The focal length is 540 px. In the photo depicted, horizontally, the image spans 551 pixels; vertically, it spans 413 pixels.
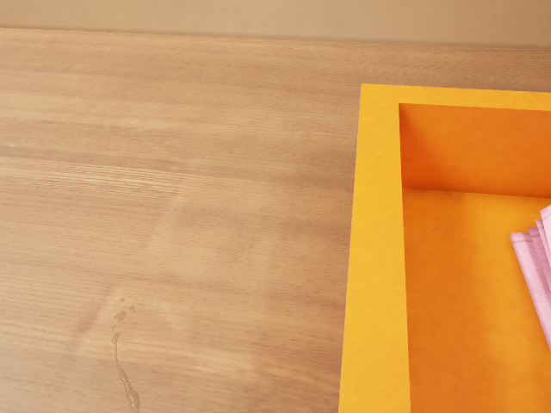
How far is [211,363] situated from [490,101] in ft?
0.701

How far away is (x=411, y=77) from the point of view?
0.479 metres

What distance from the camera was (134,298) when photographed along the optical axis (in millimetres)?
291

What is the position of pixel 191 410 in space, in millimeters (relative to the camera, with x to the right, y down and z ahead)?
(-38, 91, 240)

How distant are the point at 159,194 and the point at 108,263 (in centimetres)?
6.7

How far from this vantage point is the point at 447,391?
0.239 meters

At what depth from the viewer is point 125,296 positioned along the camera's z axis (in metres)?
0.292

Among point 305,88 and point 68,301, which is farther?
point 305,88

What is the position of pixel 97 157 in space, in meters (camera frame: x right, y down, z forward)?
(-0.131, -0.036, 0.395)

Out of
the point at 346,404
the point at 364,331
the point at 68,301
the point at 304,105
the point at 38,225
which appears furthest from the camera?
the point at 304,105

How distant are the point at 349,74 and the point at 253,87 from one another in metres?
0.088

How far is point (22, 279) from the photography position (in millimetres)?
304

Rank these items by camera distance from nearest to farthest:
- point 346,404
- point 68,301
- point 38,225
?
point 346,404 → point 68,301 → point 38,225

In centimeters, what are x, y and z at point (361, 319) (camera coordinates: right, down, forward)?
(3.1, 4.1, 19.4)

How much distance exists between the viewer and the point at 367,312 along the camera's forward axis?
0.196 metres

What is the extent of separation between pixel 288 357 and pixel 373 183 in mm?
93

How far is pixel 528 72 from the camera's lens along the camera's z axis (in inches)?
18.89

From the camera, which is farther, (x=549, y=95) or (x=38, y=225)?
(x=38, y=225)

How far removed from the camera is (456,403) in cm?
23.5

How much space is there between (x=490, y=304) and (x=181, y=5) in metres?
0.424

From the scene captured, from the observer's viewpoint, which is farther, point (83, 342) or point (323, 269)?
point (323, 269)

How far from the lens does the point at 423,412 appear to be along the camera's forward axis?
0.232 m

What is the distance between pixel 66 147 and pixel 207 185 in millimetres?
122
